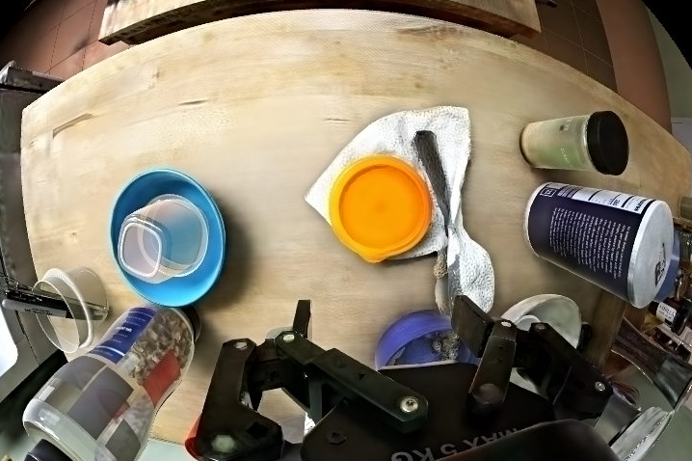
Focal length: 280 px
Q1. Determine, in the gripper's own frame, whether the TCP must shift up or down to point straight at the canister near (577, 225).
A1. up

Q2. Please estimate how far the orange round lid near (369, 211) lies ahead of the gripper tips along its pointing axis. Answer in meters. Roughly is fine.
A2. approximately 0.06 m

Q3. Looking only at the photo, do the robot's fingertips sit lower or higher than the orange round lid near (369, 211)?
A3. lower

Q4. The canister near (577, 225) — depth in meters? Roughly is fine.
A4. approximately 0.17 m

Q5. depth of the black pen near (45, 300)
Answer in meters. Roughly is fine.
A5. approximately 0.18 m

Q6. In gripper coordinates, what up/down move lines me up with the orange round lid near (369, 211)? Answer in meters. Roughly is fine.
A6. 0.05 m up

